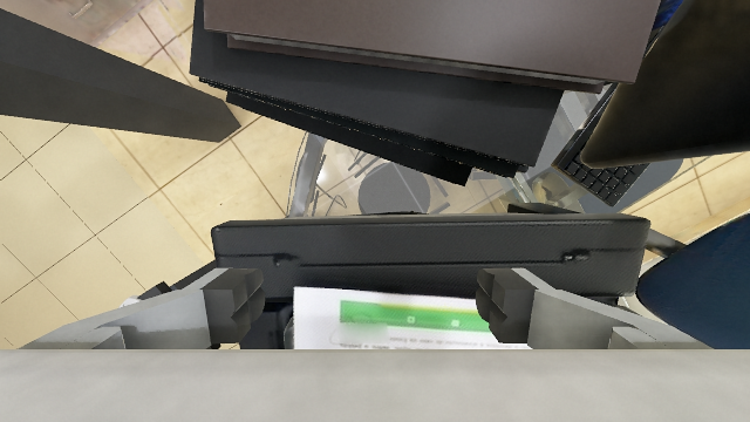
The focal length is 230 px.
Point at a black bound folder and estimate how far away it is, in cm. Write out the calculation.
Position in the image: (389, 97)
Endpoints: (192, 40), (549, 130)
Apparent size = √((549 − 192)² + (130 − 40)²) = 368 px
True size ≈ 30.3 cm
Depth = focal length × true size / apparent size = 230 × 30.3 / 368 = 18.9 cm
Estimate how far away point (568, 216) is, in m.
0.162
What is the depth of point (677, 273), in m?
0.586
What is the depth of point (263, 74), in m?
0.189
